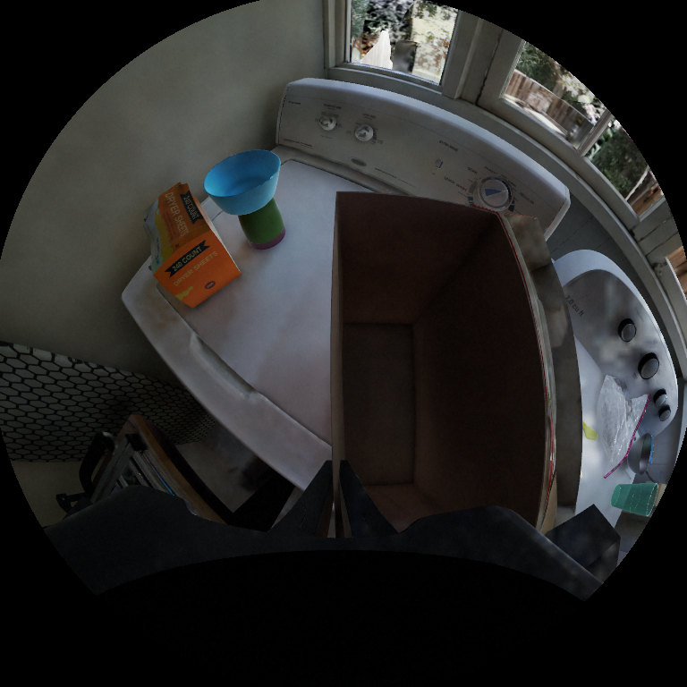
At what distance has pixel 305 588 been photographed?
1.0cm

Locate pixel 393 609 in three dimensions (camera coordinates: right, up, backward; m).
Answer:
(0.003, -0.016, -0.008)

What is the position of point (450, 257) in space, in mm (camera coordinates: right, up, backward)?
(82, 66, -166)

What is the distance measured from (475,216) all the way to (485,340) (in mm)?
81

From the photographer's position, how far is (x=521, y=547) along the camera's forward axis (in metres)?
0.009

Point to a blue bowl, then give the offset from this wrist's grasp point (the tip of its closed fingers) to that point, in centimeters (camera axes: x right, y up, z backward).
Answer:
(231, 177), offset (-17.7, 33.2, -18.5)

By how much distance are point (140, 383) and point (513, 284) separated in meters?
0.876

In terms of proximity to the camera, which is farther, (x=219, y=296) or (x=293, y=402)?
(x=219, y=296)

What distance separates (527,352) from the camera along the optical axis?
0.339ft

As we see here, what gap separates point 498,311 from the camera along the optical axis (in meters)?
0.128

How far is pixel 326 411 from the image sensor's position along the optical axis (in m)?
0.334

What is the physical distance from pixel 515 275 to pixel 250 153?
39.1cm

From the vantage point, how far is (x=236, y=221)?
419mm

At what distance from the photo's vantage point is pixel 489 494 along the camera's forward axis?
0.389 feet

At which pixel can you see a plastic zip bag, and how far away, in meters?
(609, 407), 0.305 meters

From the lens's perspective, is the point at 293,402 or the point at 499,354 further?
the point at 293,402

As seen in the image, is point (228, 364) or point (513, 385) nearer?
point (513, 385)

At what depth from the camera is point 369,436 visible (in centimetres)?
28.5

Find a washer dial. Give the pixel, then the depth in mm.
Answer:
(488, 190), 321 mm

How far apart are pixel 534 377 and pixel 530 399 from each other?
0.039 ft
